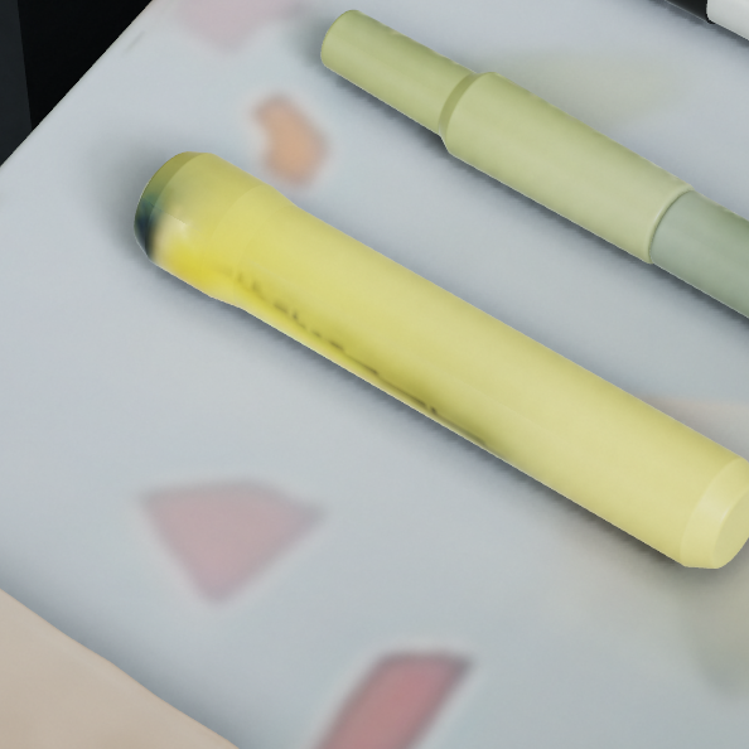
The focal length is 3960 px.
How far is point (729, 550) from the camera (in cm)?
41.2
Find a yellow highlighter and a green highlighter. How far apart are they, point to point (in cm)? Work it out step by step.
Yellow highlighter: pixel (216, 233), depth ≈ 43.2 cm
Green highlighter: pixel (535, 155), depth ≈ 44.4 cm
Difference across the image ≈ 3.6 cm
Depth difference = 44.4 - 43.2 = 1.2 cm
Straight-line distance = sqrt(difference across the image^2 + depth difference^2) = sqrt(3.6^2 + 1.2^2) = 3.8 cm
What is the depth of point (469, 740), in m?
0.401
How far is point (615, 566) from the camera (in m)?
0.416
